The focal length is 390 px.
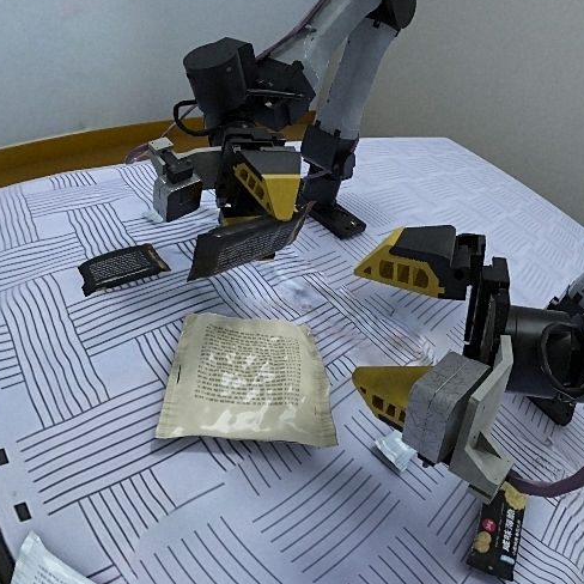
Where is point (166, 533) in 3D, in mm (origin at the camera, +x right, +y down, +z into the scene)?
(-98, 196, 263)

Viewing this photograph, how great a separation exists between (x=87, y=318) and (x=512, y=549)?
0.506 meters

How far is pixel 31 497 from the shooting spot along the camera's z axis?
24.0 centimetres

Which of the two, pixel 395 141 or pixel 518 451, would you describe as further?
pixel 395 141

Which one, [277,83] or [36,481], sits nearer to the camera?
[36,481]

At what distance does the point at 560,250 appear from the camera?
0.945 metres

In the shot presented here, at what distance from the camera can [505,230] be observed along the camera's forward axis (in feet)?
2.989

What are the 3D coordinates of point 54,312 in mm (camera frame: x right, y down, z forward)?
(-264, 27, 380)

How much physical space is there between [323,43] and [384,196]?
465mm

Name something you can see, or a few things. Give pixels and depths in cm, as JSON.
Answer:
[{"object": "black cracker pack", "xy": [259, 239], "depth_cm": 32.1}, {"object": "beige snack packet", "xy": [239, 383], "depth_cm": 34.9}]

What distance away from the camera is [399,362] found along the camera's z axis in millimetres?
469

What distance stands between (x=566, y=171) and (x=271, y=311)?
190.0 centimetres

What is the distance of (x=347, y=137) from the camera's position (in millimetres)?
575

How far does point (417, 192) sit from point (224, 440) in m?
0.789

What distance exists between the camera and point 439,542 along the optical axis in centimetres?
30.2

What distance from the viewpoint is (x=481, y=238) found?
227 millimetres

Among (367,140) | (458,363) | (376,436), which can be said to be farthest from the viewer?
(367,140)

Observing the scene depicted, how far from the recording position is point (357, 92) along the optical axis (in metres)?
0.531
